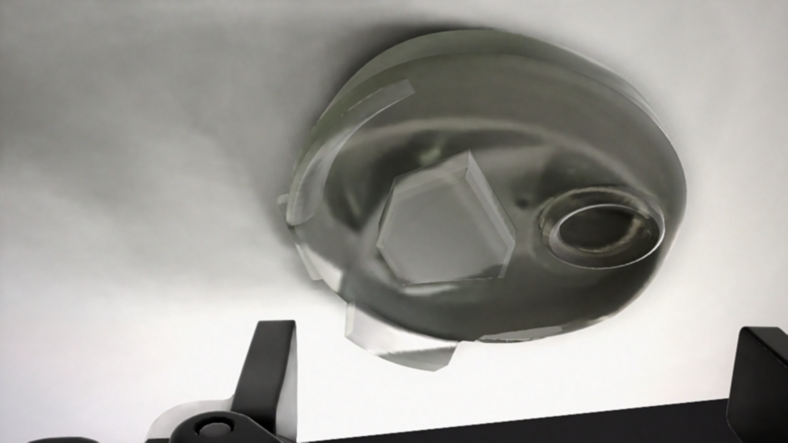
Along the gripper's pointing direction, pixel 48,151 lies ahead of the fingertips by 5 centimetres.
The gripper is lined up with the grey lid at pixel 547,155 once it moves 1 centimetre right and 4 centimetres up.
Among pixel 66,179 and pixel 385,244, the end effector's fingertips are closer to pixel 385,244.
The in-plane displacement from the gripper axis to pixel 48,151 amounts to 11 centimetres left and 3 centimetres up.
